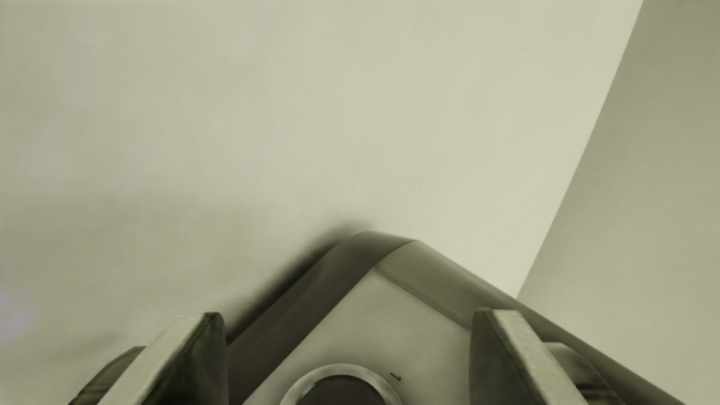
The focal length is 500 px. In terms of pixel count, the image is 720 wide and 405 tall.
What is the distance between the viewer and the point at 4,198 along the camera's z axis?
7.7 cm

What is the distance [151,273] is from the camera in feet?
0.354

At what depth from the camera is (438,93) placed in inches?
7.19

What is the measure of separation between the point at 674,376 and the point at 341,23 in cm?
59.2

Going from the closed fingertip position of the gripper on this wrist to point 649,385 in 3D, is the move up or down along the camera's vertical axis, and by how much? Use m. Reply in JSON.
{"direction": "down", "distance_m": 0.019}

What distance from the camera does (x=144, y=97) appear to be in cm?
8.9

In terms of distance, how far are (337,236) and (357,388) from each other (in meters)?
0.071

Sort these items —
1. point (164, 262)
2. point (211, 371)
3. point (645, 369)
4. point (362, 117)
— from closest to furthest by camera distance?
point (211, 371)
point (164, 262)
point (362, 117)
point (645, 369)

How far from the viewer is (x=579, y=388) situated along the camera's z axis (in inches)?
2.48

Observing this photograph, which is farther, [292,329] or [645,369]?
[645,369]

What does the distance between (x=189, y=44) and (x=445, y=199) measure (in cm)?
16.4

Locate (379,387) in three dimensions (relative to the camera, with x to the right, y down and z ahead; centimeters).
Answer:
(0.4, 3.8, 10.2)

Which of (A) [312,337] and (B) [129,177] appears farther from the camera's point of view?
(A) [312,337]

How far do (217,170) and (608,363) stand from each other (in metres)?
0.107

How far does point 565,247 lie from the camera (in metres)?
0.615

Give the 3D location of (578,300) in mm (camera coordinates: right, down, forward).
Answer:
(261, 117, 598)

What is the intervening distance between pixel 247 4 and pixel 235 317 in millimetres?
83

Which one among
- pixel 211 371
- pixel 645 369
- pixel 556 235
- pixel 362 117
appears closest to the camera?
pixel 211 371

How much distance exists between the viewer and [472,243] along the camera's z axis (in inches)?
12.19

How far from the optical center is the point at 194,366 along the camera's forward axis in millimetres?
67

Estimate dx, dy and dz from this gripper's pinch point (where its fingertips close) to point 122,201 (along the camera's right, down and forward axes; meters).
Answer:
(-0.043, -0.027, 0.009)

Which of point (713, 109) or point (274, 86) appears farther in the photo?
point (713, 109)

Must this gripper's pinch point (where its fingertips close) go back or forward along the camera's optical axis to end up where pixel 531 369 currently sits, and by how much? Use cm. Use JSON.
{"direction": "back", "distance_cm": 2.6}

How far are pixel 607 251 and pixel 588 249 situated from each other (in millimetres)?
21

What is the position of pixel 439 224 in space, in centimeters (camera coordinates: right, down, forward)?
(3.9, 1.1, 24.4)

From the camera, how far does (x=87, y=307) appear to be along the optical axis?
98mm

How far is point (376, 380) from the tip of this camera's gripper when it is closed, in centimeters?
2.1
